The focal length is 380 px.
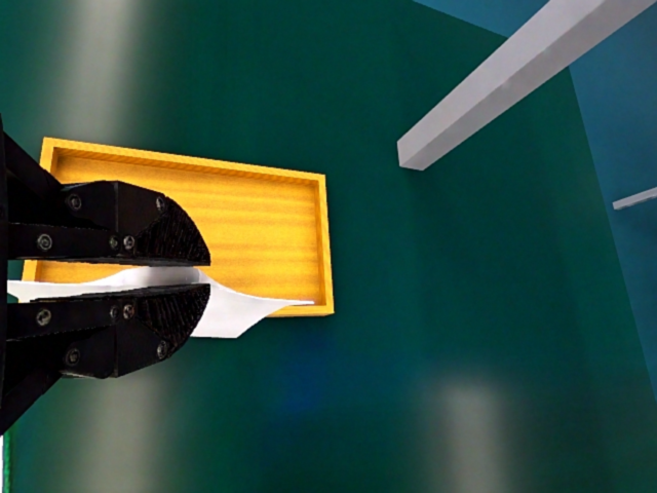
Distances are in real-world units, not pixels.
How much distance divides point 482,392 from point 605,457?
229 mm

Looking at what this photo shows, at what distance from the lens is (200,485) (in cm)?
33.2

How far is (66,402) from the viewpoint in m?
0.311

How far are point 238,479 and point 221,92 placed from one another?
1.338ft

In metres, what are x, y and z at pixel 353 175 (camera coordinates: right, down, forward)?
(0.033, -0.092, 0.489)

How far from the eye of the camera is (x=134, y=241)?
12.9 cm

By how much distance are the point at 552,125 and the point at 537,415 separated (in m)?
0.509

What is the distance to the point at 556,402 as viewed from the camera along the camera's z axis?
1.715ft

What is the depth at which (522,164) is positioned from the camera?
24.93 inches

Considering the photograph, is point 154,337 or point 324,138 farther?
point 324,138

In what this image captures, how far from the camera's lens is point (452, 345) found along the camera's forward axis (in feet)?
1.570

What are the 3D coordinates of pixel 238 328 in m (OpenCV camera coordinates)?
(-0.081, 0.073, 0.340)

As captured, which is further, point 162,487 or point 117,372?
point 162,487

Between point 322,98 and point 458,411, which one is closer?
point 458,411

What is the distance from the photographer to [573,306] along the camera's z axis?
23.19 inches

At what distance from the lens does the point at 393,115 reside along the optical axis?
1.791 ft

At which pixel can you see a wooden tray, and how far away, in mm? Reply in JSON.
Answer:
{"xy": [142, 156], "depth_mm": 364}

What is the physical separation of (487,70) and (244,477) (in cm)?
46.0
